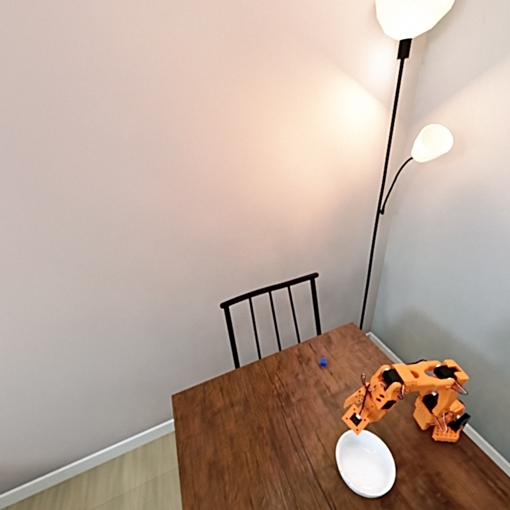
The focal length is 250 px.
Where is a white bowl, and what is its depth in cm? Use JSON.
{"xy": [368, 467], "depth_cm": 65.0}
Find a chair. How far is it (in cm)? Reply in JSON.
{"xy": [231, 332], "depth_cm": 104.2}
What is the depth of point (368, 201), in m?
1.282
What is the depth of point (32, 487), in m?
1.240
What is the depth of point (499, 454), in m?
1.184
